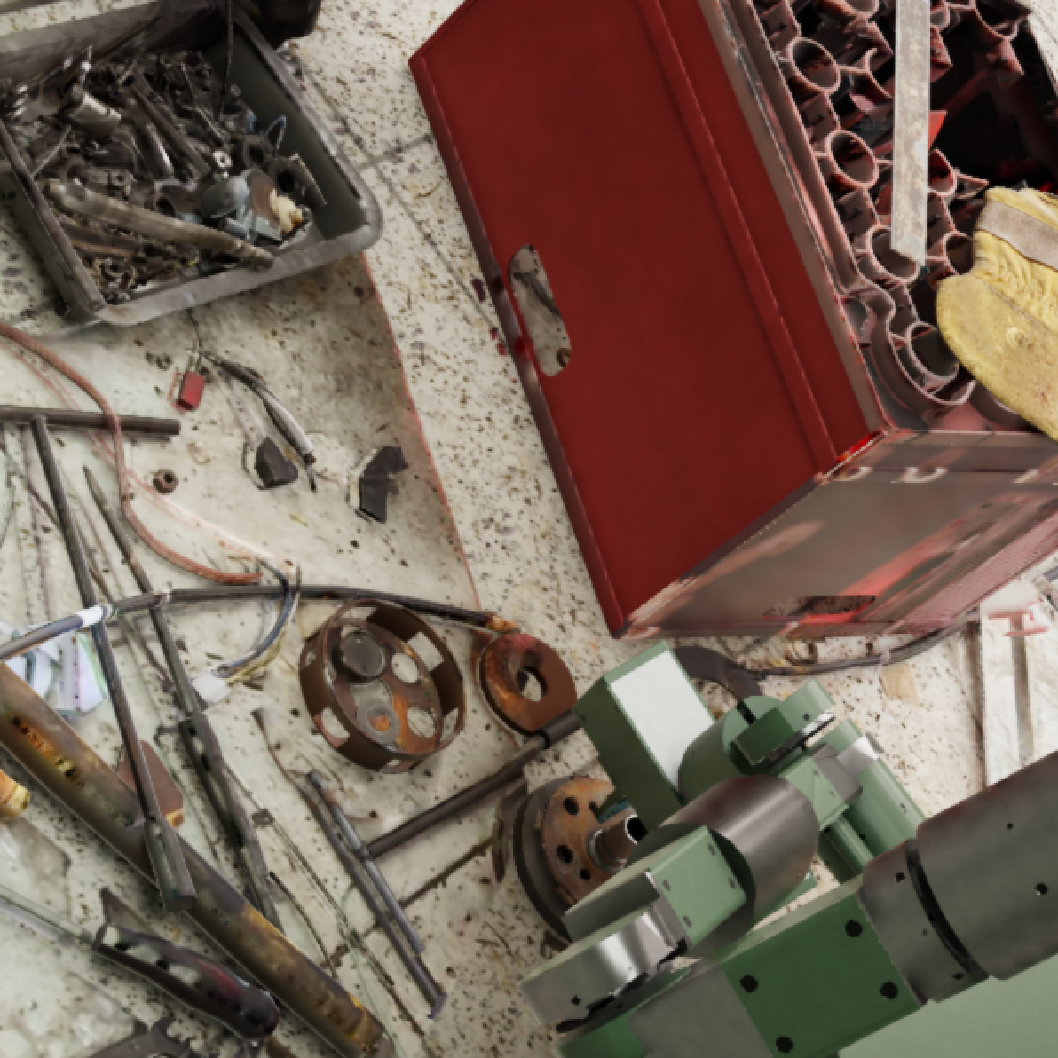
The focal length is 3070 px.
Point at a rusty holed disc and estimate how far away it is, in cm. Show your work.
Location: (371, 755)
Opposite edges: (330, 617), (433, 756)
Span in the image = sqrt((433 - 330)^2 + (756 - 617)^2) = 173 px
True span: about 10.5 cm
Depth = focal length * true span / span in the image = 3070 * 10.5 / 173 = 186.3 cm
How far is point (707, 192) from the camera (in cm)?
185.0
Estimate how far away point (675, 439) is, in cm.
187.2
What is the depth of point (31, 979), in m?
1.555
